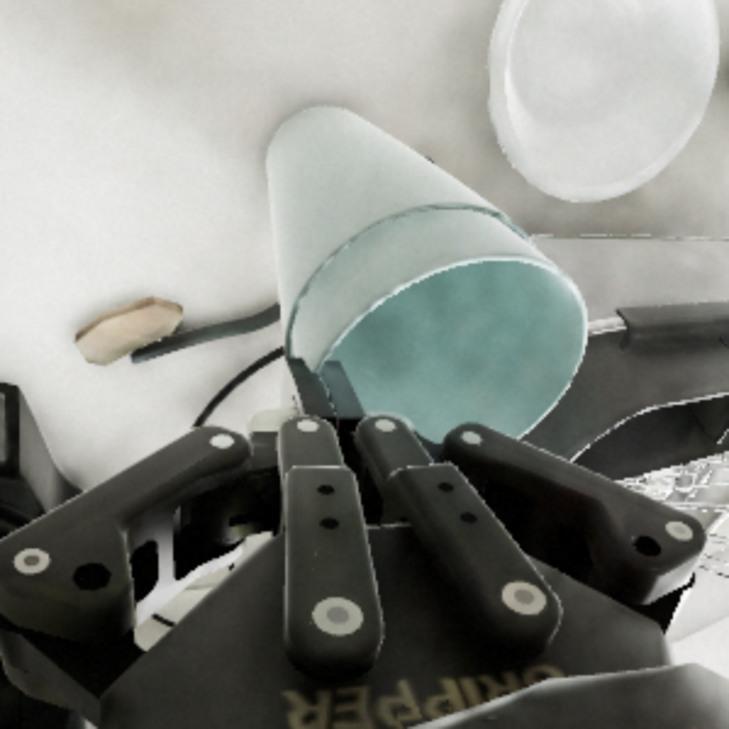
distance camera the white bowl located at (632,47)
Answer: 279 mm
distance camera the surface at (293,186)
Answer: 211 mm
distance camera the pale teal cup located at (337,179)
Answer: 192 mm
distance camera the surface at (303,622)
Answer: 66 mm
